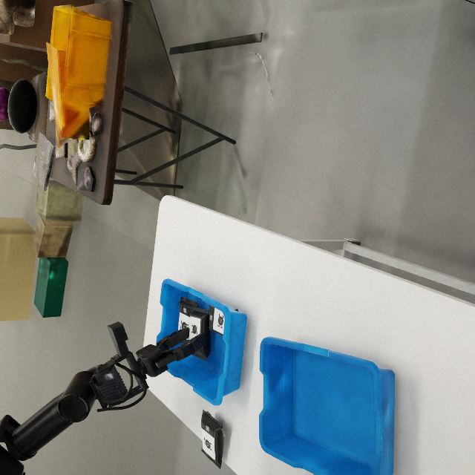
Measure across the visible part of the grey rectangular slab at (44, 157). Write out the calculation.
Actual size ≈ 22.4 cm
Edge pixels: (40, 185), (47, 137)
Size in pixels = √((47 - 40)² + (185 - 137)²) = 49 px
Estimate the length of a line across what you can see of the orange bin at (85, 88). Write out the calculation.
Actual size ≈ 45.5 cm
Edge pixels: (67, 142), (81, 10)
Size in pixels = √((81 - 67)² + (142 - 10)²) = 133 px
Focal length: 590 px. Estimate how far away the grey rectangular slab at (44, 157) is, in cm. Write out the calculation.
Depth = focal length × actual size / size in pixels = 590 × 22.4 / 49 = 269.7 cm
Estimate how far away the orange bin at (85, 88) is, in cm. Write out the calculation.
Depth = focal length × actual size / size in pixels = 590 × 45.5 / 133 = 201.8 cm
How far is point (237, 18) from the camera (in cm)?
273.1
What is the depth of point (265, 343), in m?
1.221
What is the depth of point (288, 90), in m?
2.433
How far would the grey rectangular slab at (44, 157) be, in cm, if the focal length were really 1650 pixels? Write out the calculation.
Depth = focal length × actual size / size in pixels = 1650 × 22.4 / 49 = 754.3 cm
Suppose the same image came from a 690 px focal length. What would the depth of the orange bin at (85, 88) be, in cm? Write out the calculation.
Depth = focal length × actual size / size in pixels = 690 × 45.5 / 133 = 236.1 cm
